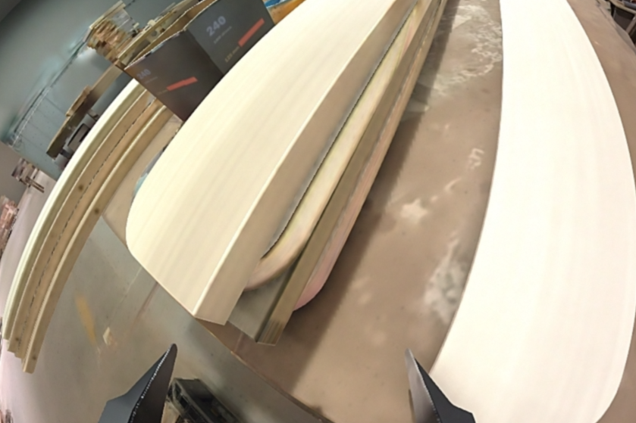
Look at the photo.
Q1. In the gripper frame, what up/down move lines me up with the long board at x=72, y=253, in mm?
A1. 101 down

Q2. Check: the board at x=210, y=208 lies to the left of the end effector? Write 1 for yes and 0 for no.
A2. 1

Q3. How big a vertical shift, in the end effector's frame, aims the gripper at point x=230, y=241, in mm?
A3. 38 up

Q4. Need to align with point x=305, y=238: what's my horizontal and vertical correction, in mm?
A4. 6 right; 23 up

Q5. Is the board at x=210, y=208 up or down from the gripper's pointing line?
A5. up

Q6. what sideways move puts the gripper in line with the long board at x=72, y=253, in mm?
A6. 355 left

